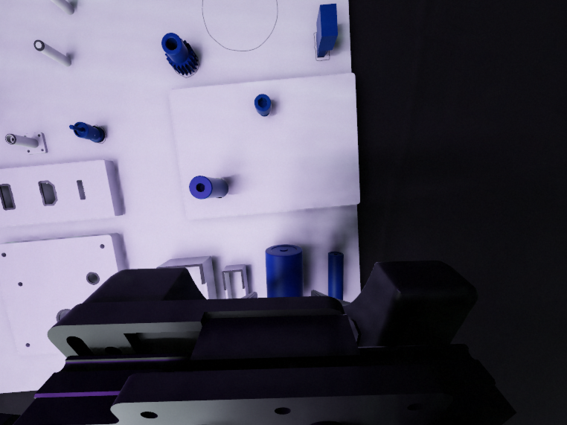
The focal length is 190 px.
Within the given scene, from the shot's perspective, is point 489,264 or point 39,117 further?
point 489,264

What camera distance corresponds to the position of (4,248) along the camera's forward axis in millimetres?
173

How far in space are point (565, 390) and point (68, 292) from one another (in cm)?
52.2

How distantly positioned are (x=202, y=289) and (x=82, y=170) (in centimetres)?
14.7

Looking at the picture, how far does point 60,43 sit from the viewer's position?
16.1cm

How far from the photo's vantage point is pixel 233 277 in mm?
185

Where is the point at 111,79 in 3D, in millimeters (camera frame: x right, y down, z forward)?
(-147, -114, 165)

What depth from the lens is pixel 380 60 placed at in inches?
6.63

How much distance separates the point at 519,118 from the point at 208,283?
0.32 metres

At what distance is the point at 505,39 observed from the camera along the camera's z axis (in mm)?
166

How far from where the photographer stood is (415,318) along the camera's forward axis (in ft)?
0.15

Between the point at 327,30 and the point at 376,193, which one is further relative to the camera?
the point at 376,193

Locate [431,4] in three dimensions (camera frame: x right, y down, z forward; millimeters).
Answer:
(128, -179, 163)

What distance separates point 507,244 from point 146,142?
357 mm

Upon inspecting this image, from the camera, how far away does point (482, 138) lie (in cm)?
17.6

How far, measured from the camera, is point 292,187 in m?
0.16

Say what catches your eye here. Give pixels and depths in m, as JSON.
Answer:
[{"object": "thin blue rod", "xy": [332, 256], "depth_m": 0.170}, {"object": "small blue stepped cylinder", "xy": [89, 131], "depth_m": 0.156}, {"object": "large blue cylinder", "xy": [282, 275], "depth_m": 0.151}, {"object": "blue upright peg", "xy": [203, 185], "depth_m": 0.131}]

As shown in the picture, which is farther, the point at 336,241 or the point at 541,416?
the point at 541,416
